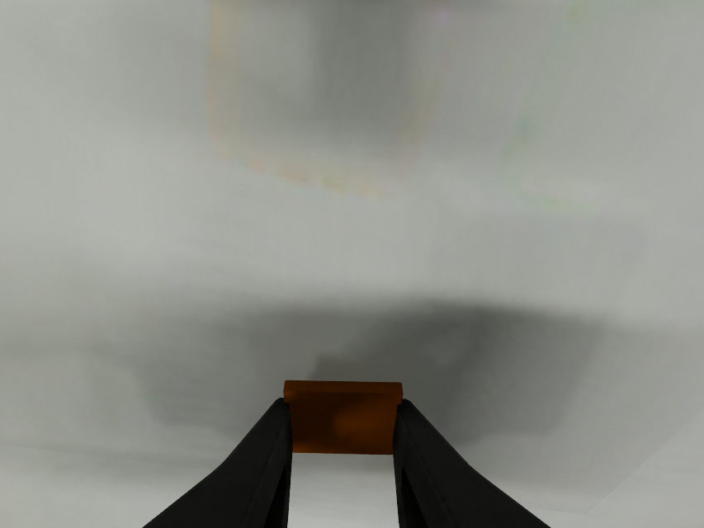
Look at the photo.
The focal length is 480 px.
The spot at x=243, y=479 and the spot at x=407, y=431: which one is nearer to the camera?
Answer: The spot at x=243, y=479
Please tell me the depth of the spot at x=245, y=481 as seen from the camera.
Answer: 70 millimeters
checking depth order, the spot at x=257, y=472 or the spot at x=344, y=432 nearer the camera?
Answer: The spot at x=257, y=472
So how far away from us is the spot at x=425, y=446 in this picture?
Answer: 84 millimeters
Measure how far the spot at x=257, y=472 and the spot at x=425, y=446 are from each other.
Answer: 29 millimeters
